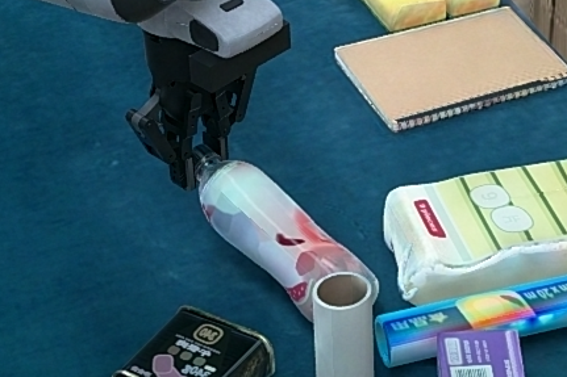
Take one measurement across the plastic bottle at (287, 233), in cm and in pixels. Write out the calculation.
Actual span ≈ 5.9 cm
Opposite edges: (257, 264), (306, 214)
Span in the image = sqrt((306 - 257)^2 + (264 - 214)^2) = 70 px
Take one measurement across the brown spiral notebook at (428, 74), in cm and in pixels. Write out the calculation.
Actual span ≈ 21.0 cm
Opposite edges: (360, 91), (547, 45)
Span in the image = sqrt((547 - 360)^2 + (91 - 45)^2) = 193 px
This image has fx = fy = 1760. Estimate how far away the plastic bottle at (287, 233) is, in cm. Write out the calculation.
Depth = focal length * actual span / span in the image = 1760 * 5.9 / 70 = 148.3 cm
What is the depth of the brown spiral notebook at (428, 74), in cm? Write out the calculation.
Depth = focal length * actual span / span in the image = 1760 * 21.0 / 193 = 191.5 cm
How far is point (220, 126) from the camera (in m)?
1.550
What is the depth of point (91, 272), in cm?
157.7
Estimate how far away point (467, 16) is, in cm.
191.6
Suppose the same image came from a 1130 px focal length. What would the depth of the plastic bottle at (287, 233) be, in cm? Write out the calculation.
Depth = focal length * actual span / span in the image = 1130 * 5.9 / 70 = 95.2 cm
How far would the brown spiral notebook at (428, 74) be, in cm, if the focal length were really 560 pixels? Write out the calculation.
Depth = focal length * actual span / span in the image = 560 * 21.0 / 193 = 60.9 cm
